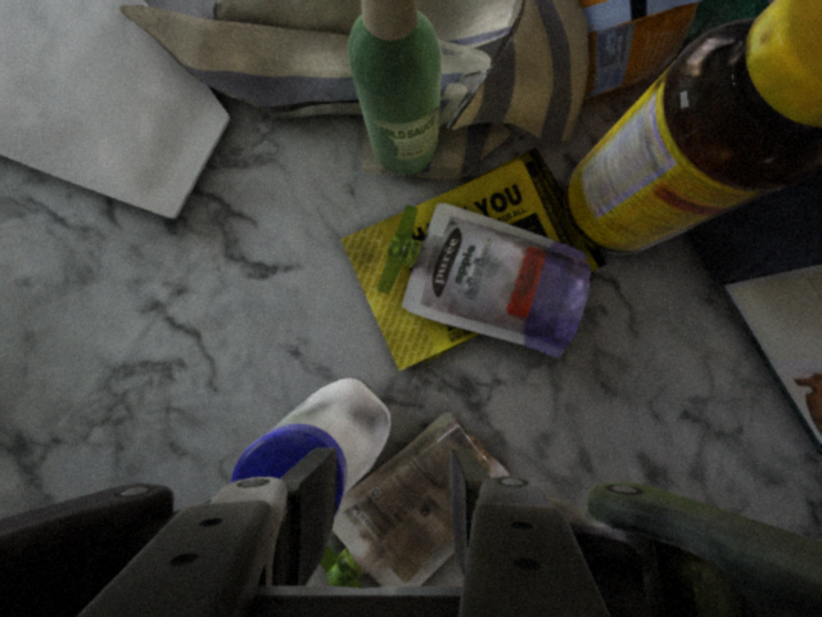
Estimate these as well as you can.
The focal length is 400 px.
Would a 0.033 m slot accommodate the food pouch at (460, 283) widthwise? No
Which has the larger depth value, the food pouch at (460, 283) or the yellow lidded brown jar at (674, 166)? Answer in a sentence. As for the food pouch at (460, 283) and the yellow lidded brown jar at (674, 166), the farther away is the food pouch.
At what distance from the camera does the yellow packet at (549, 176) appear? Answer in a sentence. From where the picture was taken, the yellow packet at (549, 176) is about 0.299 m away.
Determine the length of the food pouch at (460, 283). Answer in a sentence. Measured along its longest side, the food pouch at (460, 283) is about 0.111 m.
How far does the camera sit from the green bottle at (409, 102)? Answer in a sentence. The green bottle at (409, 102) lies at roughly 0.207 m from the camera.
